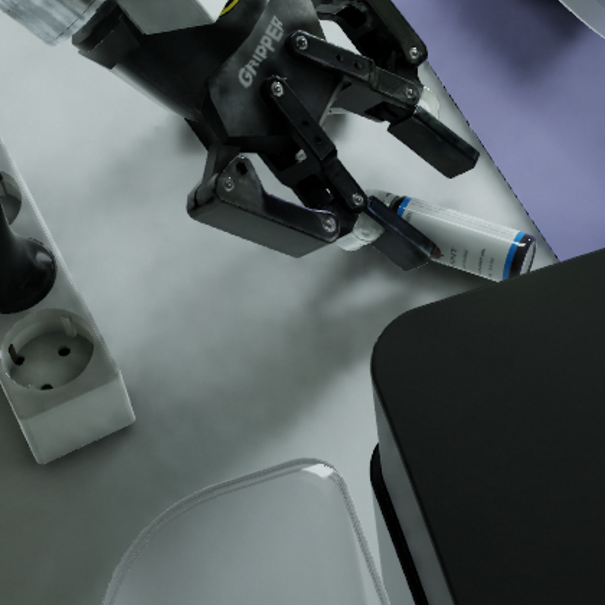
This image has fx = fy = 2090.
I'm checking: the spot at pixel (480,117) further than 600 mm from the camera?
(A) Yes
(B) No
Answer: (A)
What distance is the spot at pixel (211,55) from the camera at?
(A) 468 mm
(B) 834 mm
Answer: (B)
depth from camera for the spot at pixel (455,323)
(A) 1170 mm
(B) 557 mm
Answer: (B)
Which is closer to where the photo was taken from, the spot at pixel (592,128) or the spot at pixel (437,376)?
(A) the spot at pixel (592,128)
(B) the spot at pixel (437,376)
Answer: (B)
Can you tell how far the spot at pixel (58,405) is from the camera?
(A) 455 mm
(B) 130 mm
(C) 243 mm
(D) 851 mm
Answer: (D)
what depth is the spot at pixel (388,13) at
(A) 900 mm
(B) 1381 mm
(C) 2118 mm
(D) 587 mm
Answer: (A)
